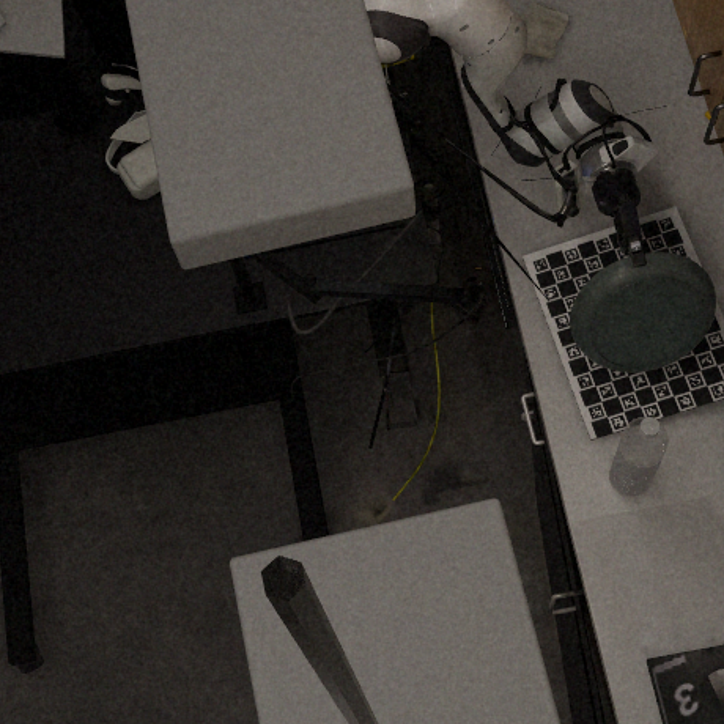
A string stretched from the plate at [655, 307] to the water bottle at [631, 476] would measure 0.9 ft.
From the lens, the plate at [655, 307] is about 7.6 ft away.
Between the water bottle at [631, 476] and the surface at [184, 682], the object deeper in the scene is the surface at [184, 682].
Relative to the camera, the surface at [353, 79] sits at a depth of 3.3 ft.
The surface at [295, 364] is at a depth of 11.1 ft.
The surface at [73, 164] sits 9.3 ft from the camera.
